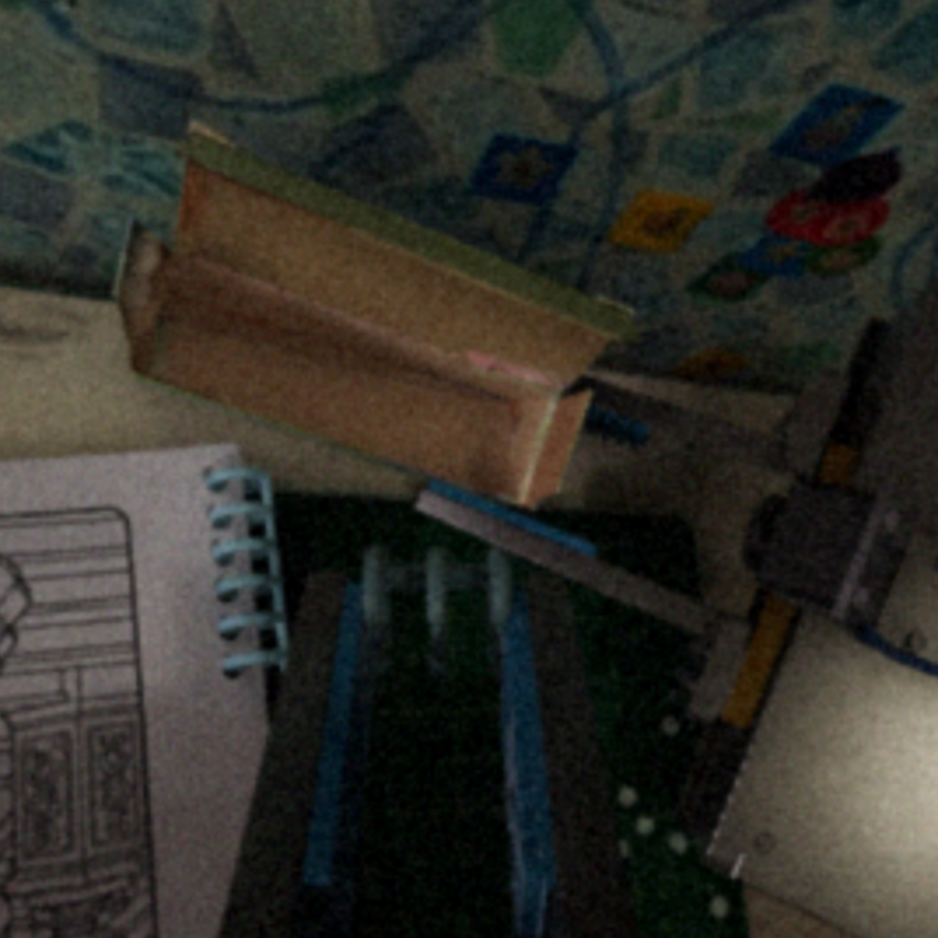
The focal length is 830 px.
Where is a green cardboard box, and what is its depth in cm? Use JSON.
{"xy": [488, 421], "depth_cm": 24.8}
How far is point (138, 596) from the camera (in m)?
0.199
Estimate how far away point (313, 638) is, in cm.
11.2
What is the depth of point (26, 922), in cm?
17.4
